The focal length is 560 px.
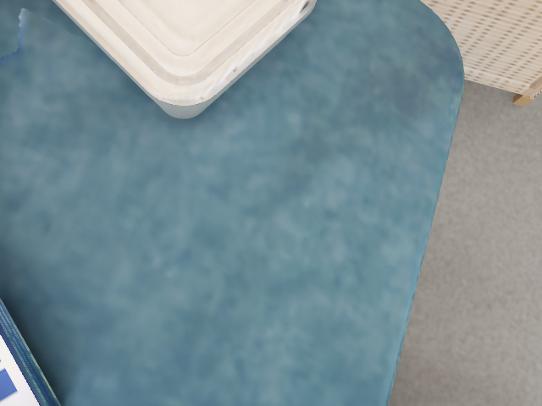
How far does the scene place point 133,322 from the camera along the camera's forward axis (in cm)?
33.3

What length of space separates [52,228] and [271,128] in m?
0.154

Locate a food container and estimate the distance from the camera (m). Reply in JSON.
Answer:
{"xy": [196, 111], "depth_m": 0.354}

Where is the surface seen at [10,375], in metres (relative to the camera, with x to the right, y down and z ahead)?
(-0.131, 0.087, 0.280)

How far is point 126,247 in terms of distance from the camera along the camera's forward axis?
34.4cm

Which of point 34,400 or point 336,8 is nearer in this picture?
point 34,400

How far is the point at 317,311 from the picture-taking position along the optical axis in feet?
1.152

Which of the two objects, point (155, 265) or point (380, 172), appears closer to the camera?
point (155, 265)

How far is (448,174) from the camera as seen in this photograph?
4.036ft

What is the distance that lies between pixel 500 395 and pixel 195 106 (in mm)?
1045

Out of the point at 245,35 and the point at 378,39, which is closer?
the point at 245,35

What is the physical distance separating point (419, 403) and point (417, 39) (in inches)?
34.47

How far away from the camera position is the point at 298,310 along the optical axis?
35.0 cm

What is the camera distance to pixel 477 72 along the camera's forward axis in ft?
4.005

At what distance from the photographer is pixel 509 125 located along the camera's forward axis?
128.5cm

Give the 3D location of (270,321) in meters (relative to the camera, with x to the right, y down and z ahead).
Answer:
(0.000, 0.074, 0.345)

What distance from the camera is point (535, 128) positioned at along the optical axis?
129.3cm

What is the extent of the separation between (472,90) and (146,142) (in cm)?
110.6
